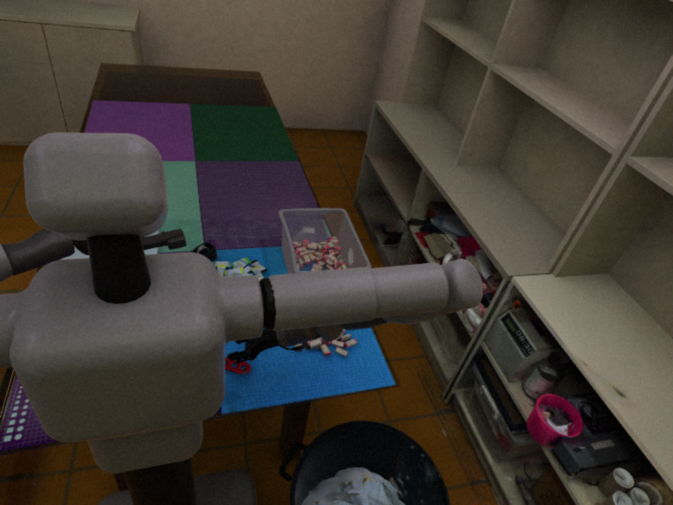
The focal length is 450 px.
1. Order the green cutting mat at pixel (263, 143) and the pink cup at pixel (554, 412) by distance to the camera: which is closest?
the pink cup
2. Camera-to-clear case at pixel (480, 394) range?
~1.86 metres
3. Which is the far one, the spot at pixel (656, 251) or the spot at pixel (571, 32)?
the spot at pixel (571, 32)
4. Work out how much farther the spot at pixel (371, 460) lies from the camera than the spot at pixel (349, 274) does.
~0.74 metres
